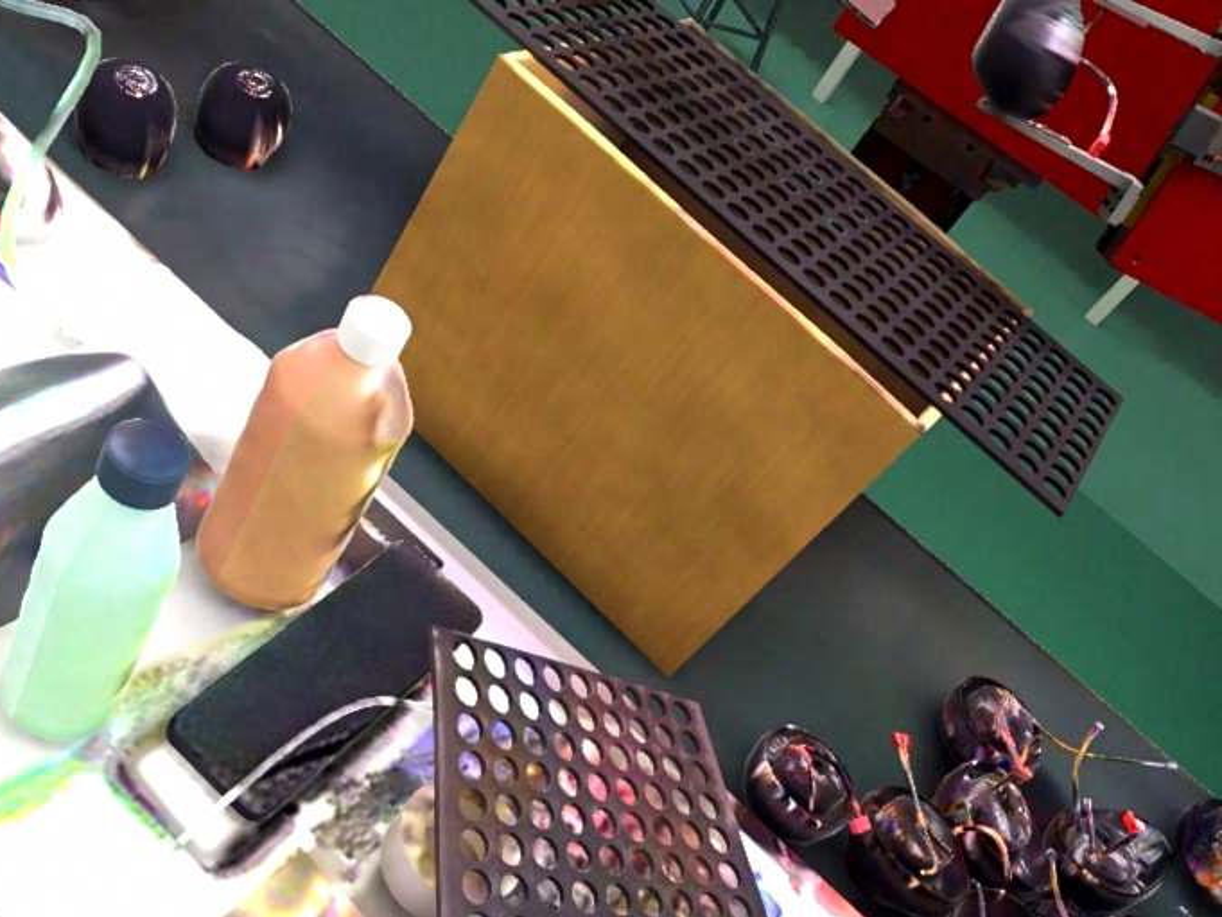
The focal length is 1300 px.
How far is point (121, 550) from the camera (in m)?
0.461
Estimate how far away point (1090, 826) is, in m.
0.770
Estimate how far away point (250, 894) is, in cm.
54.0
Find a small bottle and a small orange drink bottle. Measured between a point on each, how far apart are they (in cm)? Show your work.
Small bottle: pixel (110, 611), depth ≈ 47.5 cm
Small orange drink bottle: pixel (279, 541), depth ≈ 59.1 cm
Offset in the image plane ≈ 4.6 cm
Depth offset = 59.1 - 47.5 = 11.6 cm
Straight-line distance = sqrt(offset in the image plane^2 + depth offset^2) = sqrt(4.6^2 + 11.6^2) = 12.5 cm
